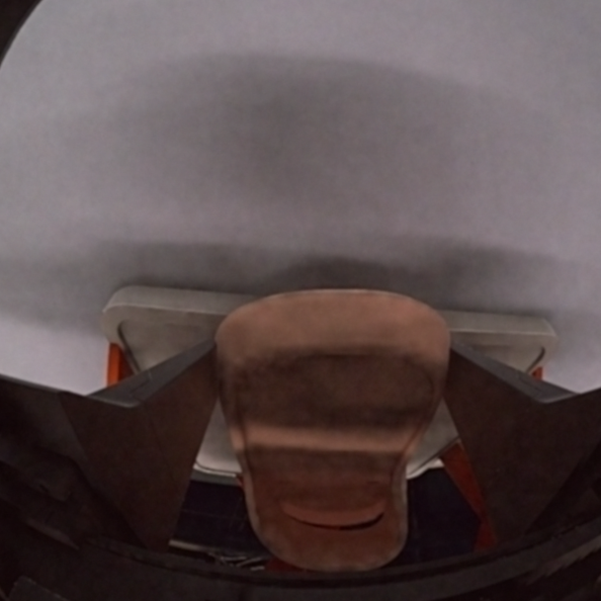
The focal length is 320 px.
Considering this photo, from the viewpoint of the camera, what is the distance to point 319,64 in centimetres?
7.1

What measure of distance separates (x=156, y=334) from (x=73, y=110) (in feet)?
0.334

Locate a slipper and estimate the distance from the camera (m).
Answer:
(323, 409), 0.107 m

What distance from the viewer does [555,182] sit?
0.087 m

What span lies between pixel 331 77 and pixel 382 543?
0.751ft

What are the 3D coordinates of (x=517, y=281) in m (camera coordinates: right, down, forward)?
(0.099, -0.008, 0.122)

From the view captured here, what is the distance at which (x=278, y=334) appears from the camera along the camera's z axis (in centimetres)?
8.1

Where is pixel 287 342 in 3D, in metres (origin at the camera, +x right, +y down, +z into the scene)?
(-0.003, 0.010, 0.079)

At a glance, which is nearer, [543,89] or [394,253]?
[543,89]

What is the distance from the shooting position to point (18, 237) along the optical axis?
111 mm

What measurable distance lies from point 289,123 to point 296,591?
0.337ft

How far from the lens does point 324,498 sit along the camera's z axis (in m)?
0.228

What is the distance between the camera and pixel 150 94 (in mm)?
75

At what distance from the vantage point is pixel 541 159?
0.083 metres

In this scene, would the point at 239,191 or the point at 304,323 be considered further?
the point at 239,191

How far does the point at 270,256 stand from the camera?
0.119 m

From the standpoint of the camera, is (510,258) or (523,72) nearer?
(523,72)

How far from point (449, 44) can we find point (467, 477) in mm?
263
